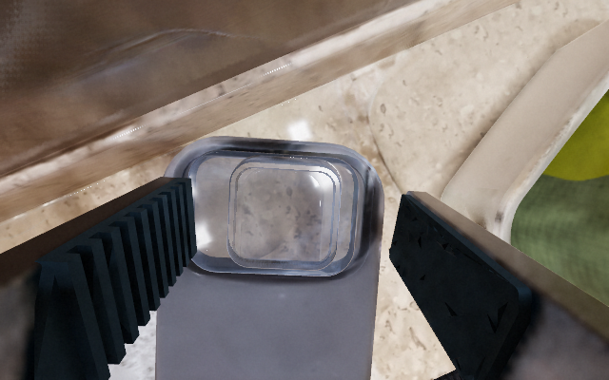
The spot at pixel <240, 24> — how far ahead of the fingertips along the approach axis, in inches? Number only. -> 3.2
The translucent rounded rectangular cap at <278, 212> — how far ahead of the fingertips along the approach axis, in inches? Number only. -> 0.4
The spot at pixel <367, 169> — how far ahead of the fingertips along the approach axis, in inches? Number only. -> 1.3
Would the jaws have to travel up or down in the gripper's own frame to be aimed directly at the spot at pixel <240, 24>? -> up
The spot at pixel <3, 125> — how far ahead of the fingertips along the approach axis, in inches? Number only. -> 2.6
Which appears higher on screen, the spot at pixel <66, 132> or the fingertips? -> the spot at pixel <66, 132>
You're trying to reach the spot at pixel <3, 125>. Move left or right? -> left
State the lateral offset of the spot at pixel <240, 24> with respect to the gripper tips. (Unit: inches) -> 1.1 left
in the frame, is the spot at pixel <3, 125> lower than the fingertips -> no
